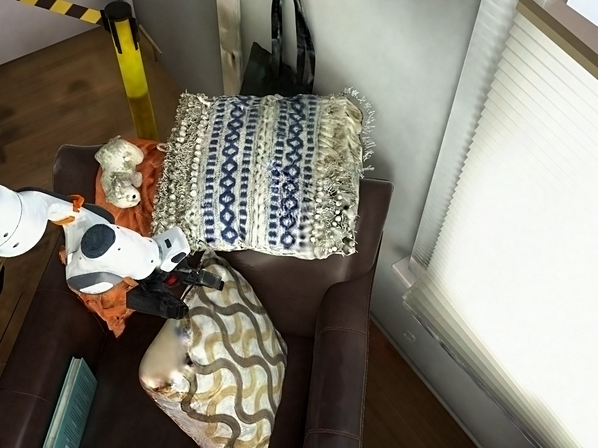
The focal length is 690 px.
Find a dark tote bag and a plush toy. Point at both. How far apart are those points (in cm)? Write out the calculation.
Dark tote bag: at (259, 67), depth ≈ 217.2 cm
Plush toy: at (112, 153), depth ≈ 164.4 cm
Difference in the image plane ≈ 45.7 cm
Depth difference = 217.2 − 164.4 = 52.8 cm
Total distance = √(difference in the image plane² + depth difference²) = √(45.7² + 52.8²) = 69.8 cm
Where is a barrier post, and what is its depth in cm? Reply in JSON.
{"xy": [139, 104], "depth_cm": 203.2}
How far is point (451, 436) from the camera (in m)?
2.24
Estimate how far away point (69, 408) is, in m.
1.64
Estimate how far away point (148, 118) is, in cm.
208.9
